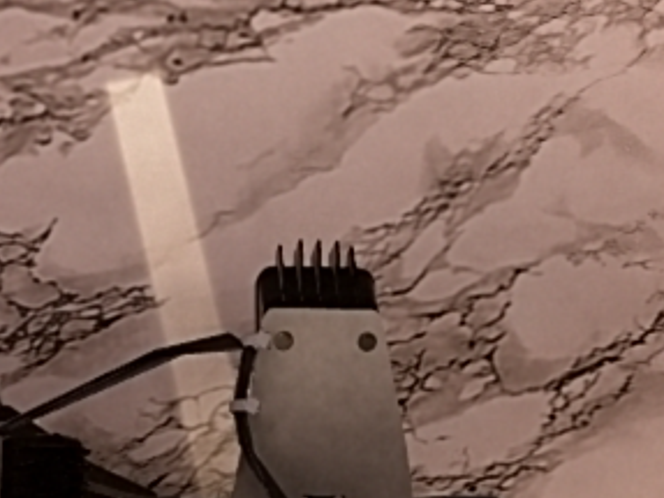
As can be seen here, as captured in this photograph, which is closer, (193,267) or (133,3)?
(193,267)

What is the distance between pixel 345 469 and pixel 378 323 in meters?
0.043

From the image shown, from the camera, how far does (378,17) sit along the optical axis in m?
0.714

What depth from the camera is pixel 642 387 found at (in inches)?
25.64

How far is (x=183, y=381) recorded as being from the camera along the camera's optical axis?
0.644m

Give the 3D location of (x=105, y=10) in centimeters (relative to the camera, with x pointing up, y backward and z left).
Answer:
(10.5, -71.0, 10.0)

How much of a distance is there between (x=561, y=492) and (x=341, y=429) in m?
0.210

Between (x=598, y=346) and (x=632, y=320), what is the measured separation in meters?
0.019

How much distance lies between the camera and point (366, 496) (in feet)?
1.477

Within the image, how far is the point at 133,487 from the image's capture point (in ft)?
1.972

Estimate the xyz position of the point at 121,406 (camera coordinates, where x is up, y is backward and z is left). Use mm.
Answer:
(-64, -638, 85)

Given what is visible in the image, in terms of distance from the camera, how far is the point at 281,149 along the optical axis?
0.687m

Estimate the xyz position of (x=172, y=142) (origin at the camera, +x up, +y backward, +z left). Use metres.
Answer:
(0.046, -0.686, 0.069)

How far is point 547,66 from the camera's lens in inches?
27.88

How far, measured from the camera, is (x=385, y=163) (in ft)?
2.252

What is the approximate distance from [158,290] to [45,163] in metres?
0.077

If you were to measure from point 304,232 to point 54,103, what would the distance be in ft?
0.406

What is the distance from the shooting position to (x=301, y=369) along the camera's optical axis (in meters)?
0.450

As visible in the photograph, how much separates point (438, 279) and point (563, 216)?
6.1 cm
